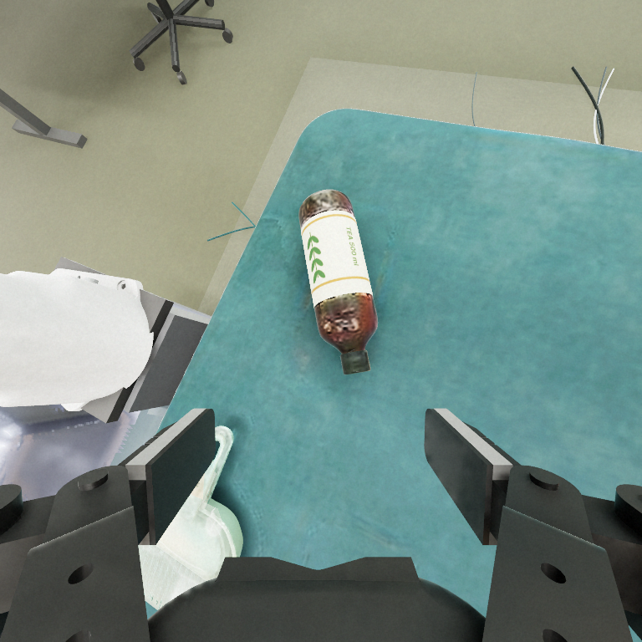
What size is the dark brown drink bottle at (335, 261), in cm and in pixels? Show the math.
Physical size ≈ 17.2 cm
Edges: (321, 190), (353, 351)
Apparent size = √((353 - 321)² + (351 - 190)²) = 164 px
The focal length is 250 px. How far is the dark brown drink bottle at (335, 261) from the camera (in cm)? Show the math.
Depth = focal length · physical size / apparent size = 250 · 17.2 / 164 = 26.2 cm
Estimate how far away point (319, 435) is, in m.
0.281
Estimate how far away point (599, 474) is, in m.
0.234
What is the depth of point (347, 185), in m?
0.333
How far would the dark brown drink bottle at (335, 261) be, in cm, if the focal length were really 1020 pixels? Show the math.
Depth = focal length · physical size / apparent size = 1020 · 17.2 / 164 = 107.0 cm
